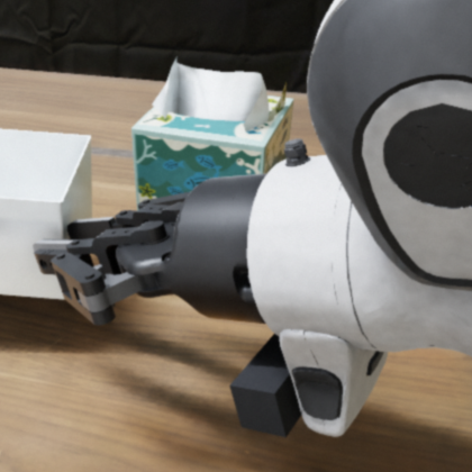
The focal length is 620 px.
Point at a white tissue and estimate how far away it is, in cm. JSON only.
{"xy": [181, 87], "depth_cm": 52.9}
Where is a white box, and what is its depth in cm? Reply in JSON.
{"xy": [20, 185], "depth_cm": 51.8}
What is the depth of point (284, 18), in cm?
88.3
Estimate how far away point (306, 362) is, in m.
0.282
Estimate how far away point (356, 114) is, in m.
0.170
